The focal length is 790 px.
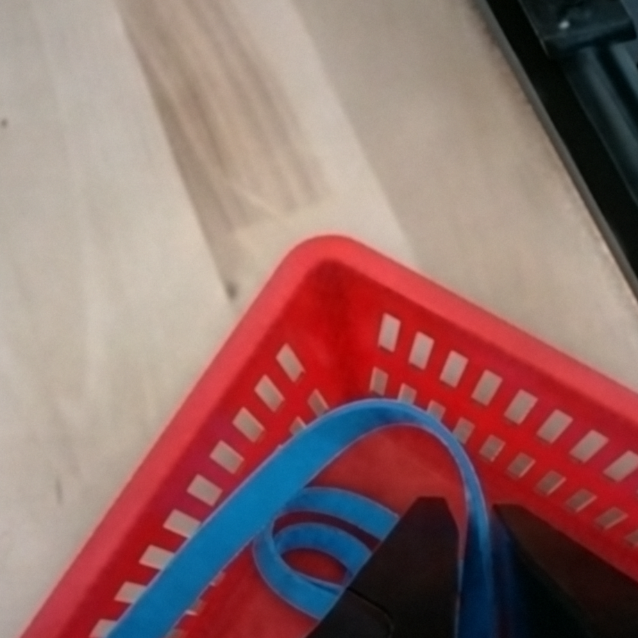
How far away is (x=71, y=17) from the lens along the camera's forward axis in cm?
23.0

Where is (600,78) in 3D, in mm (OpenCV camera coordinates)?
(76, -65, 215)

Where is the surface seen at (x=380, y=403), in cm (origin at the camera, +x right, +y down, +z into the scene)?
(0.8, 1.1, 10.5)

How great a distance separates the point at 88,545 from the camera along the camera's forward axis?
4.89 inches

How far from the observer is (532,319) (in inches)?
7.52

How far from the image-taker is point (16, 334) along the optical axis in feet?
0.653

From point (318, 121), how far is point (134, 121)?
0.161 ft

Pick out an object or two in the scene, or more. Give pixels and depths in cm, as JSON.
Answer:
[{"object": "red basket", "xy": [318, 320], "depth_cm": 15.0}, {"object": "twisted blue rubber ring", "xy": [327, 534], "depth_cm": 16.5}]

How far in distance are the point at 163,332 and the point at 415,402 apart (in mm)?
67

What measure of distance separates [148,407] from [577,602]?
5.41 inches

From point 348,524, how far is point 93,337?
7.8 centimetres

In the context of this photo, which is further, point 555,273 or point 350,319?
point 555,273

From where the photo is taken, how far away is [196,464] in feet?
0.439

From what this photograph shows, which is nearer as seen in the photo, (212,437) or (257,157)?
(212,437)

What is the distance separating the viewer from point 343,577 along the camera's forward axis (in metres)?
0.173

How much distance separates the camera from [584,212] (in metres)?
0.200

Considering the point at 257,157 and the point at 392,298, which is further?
the point at 257,157

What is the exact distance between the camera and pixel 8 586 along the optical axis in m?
0.179
